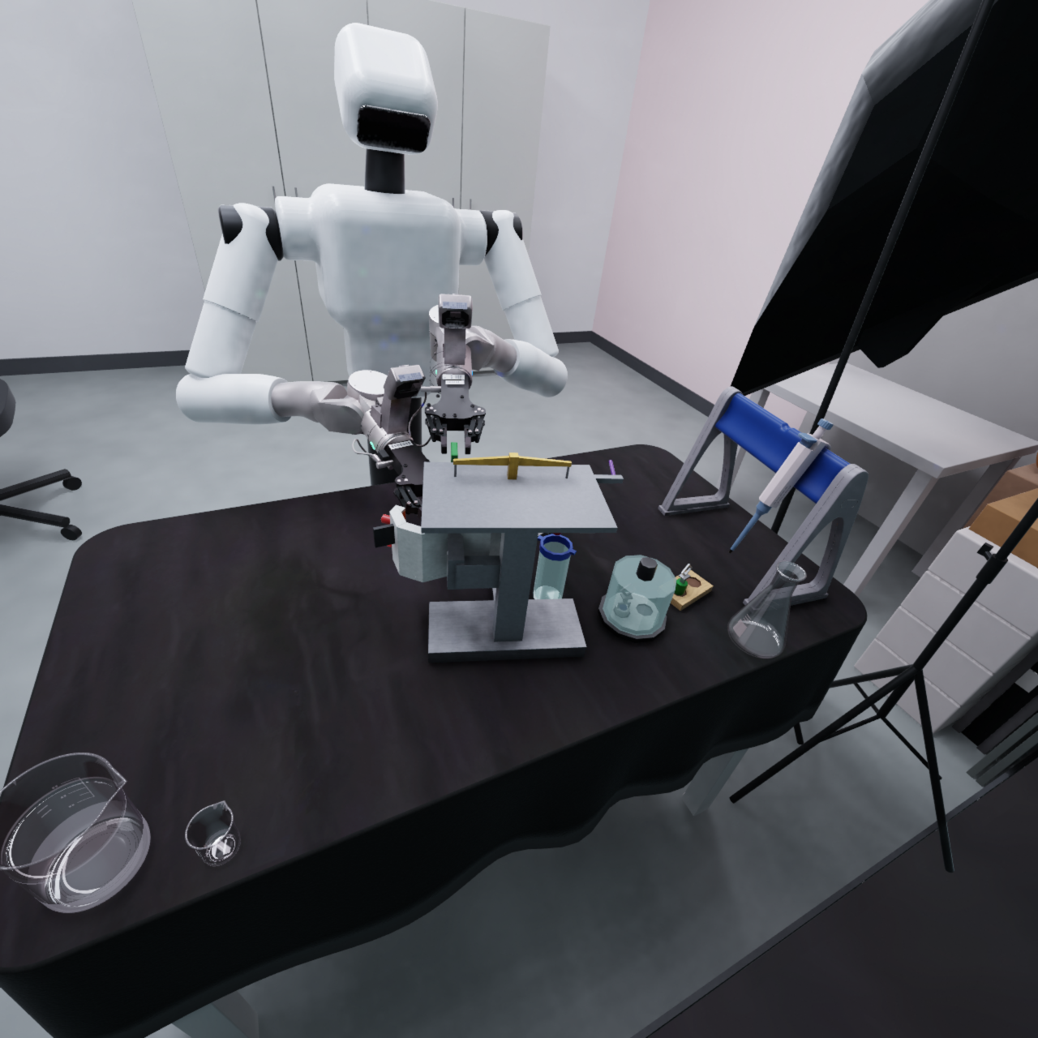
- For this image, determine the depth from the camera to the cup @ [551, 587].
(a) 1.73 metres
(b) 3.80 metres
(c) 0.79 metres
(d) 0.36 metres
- (c)
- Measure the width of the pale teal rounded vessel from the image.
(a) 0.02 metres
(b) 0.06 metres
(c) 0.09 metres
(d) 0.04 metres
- (c)
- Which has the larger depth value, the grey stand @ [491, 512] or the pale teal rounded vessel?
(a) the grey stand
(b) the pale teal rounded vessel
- (b)
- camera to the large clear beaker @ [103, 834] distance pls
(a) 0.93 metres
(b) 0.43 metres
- (b)
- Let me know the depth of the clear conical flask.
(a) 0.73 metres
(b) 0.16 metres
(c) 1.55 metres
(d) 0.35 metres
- (a)
